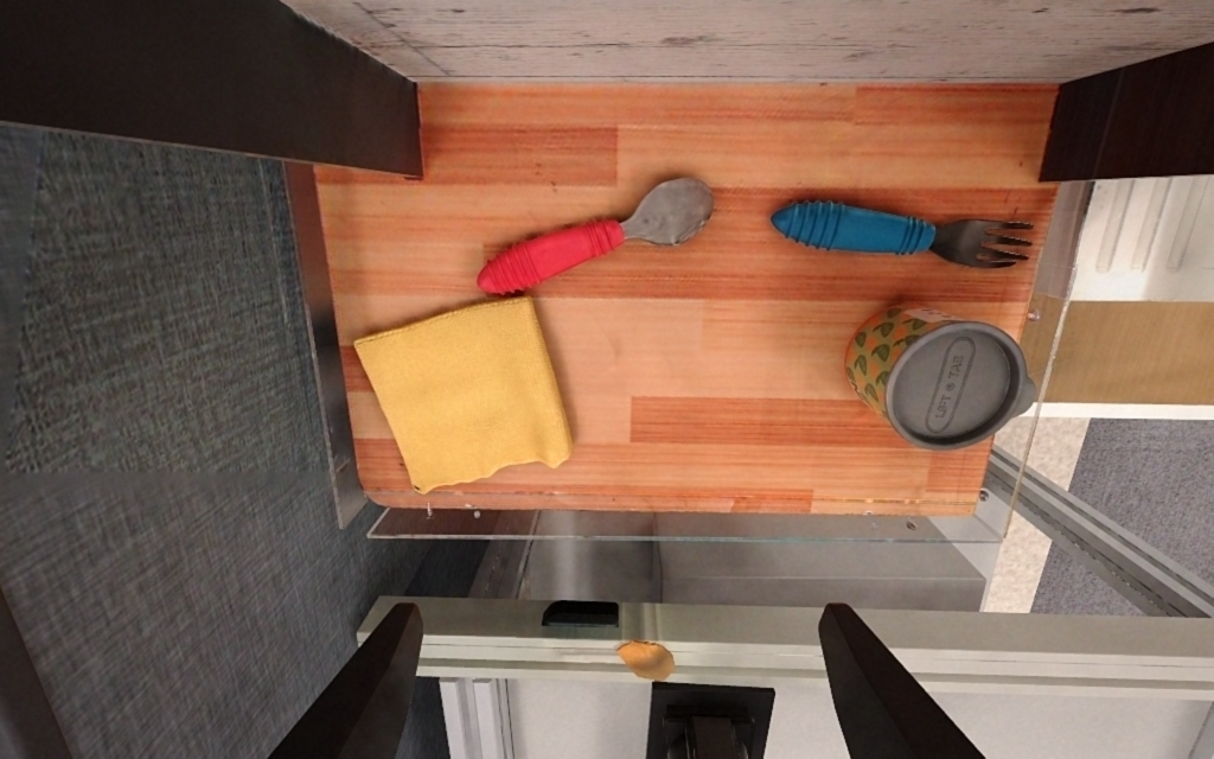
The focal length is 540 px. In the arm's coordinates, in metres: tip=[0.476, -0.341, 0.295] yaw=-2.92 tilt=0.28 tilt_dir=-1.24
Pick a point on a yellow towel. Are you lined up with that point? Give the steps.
Yellow towel: at (472, 368)
Going straight down, the gripper lands at: (623, 353)
Offset right in the image ≈ -0.088 m
Offset up in the image ≈ -0.008 m
Image right, in the arm's axes = (cos(yaw), sin(yaw)) = (cos(-2.92), sin(-2.92)) = (-0.976, -0.220)
Image up, in the arm's axes = (-sin(yaw), cos(yaw)) = (0.220, -0.976)
Move = offset right × image right + offset up × image up = -0.088 × (-0.976, -0.220) + (-0.008) × (0.220, -0.976) = (0.084, 0.027) m
Target = tip + move = (0.476, -0.341) + (0.084, 0.027) = (0.560, -0.314) m
Length of the move = √(0.084² + 0.027²) = 0.088 m
Lined up (within 0.02 m)? 0.088 ≥ 0.02, so no
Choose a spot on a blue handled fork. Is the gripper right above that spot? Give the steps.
Blue handled fork: at (881, 230)
Going straight down, the gripper lands at: (623, 353)
Offset right in the image ≈ 0.133 m
Offset up in the image ≈ 0.072 m
Image right, in the arm's axes = (cos(yaw), sin(yaw)) = (cos(-2.92), sin(-2.92)) = (-0.976, -0.220)
Image up, in the arm's axes = (-sin(yaw), cos(yaw)) = (0.220, -0.976)
Move = offset right × image right + offset up × image up = 0.133 × (-0.976, -0.220) + 0.072 × (0.220, -0.976) = (-0.114, -0.100) m
Target = tip + move = (0.476, -0.341) + (-0.114, -0.100) = (0.362, -0.441) m
Length of the move = √((-0.114)² + (-0.100)²) = 0.152 m
Lined up (within 0.02 m)? 0.152 ≥ 0.02, so no
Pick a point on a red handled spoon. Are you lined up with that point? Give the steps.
Red handled spoon: at (676, 208)
Going straight down, the gripper lands at: (623, 353)
Offset right in the image ≈ 0.027 m
Offset up in the image ≈ 0.082 m
Image right, in the arm's axes = (cos(yaw), sin(yaw)) = (cos(-2.92), sin(-2.92)) = (-0.976, -0.220)
Image up, in the arm's axes = (-sin(yaw), cos(yaw)) = (0.220, -0.976)
Move = offset right × image right + offset up × image up = 0.027 × (-0.976, -0.220) + 0.082 × (0.220, -0.976) = (-0.008, -0.086) m
Target = tip + move = (0.476, -0.341) + (-0.008, -0.086) = (0.468, -0.427) m
Length of the move = √((-0.008)² + (-0.086)²) = 0.086 m
Lined up (within 0.02 m)? 0.086 ≥ 0.02, so no
